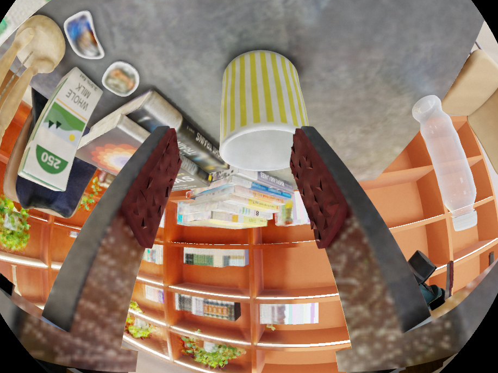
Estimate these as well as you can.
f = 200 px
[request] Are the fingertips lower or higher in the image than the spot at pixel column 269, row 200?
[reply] higher
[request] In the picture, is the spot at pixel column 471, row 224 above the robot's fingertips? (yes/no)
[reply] no
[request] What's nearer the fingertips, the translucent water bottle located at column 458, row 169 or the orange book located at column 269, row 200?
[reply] the translucent water bottle
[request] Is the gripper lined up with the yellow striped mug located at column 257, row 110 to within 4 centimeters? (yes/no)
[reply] yes
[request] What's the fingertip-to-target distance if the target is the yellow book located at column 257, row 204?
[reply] approx. 42.1 centimeters
